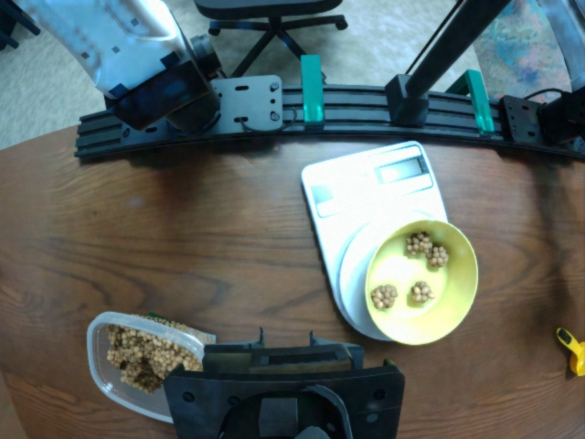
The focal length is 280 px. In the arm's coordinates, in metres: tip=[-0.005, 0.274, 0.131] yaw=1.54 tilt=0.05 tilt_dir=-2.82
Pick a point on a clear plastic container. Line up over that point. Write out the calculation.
Clear plastic container: pixel (139, 402)
Spot straight below the gripper: (291, 306)
Offset right in the image ≈ -0.177 m
Offset up in the image ≈ -0.118 m
Image right, in the arm's axes = (cos(yaw), sin(yaw)) = (cos(1.54), sin(1.54)) = (0.031, 1.000)
Image up, in the arm's axes = (-sin(yaw), cos(yaw)) = (-1.000, 0.031)
Move = offset right * image right + offset up * image up = -0.177 * (0.031, 1.000) + (-0.118) * (-1.000, 0.031) = (0.113, -0.181) m
Target = tip + move = (-0.005, 0.274) + (0.113, -0.181) = (0.108, 0.093) m
Length of the move = sqrt(0.113^2 + (-0.181)^2) = 0.213 m
Lined up before moving (within 0.02 m)? 0.213 >= 0.02, so no
